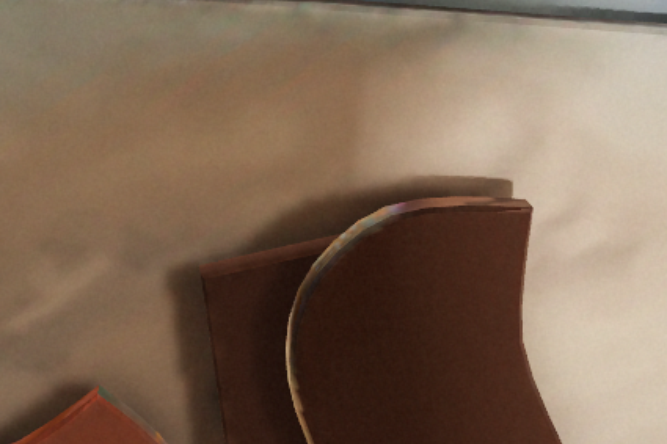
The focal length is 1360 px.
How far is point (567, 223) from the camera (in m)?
0.182
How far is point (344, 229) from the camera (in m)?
0.182
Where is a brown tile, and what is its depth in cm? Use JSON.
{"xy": [267, 408], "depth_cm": 18.7}
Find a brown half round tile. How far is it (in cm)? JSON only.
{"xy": [361, 328], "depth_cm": 17.8}
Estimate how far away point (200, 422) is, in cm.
19.3
